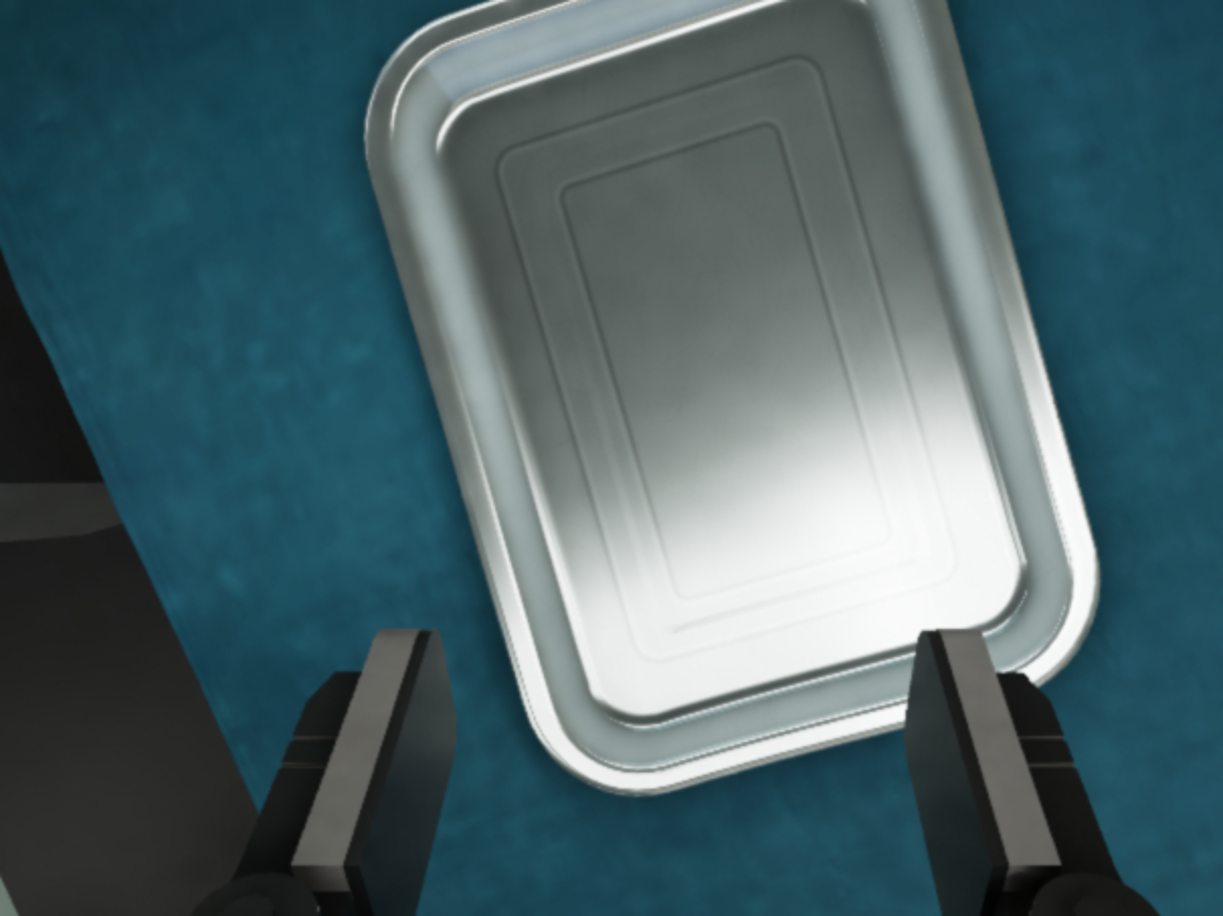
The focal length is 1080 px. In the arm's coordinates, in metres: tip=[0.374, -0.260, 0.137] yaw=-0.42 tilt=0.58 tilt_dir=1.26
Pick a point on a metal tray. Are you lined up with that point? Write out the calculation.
Metal tray: at (759, 191)
Spot straight below the gripper: (734, 557)
Error right in the image ≈ 0.008 m
Error up in the image ≈ 0.121 m
Image right, in the arm's axes = (cos(yaw), sin(yaw)) = (cos(-0.42), sin(-0.42)) = (0.913, -0.408)
Image up, in the arm's axes = (-sin(yaw), cos(yaw)) = (0.408, 0.913)
Move = error right · image right + error up · image up = 0.008 · (0.913, -0.408) + 0.121 · (0.408, 0.913) = (0.057, 0.107) m
New position = tip + move = (0.374, -0.260) + (0.057, 0.107) = (0.431, -0.153) m
Distance to move = √(0.057² + 0.107²) = 0.121 m
Lined up (within 0.02 m)? 0.121 ≥ 0.02, so no
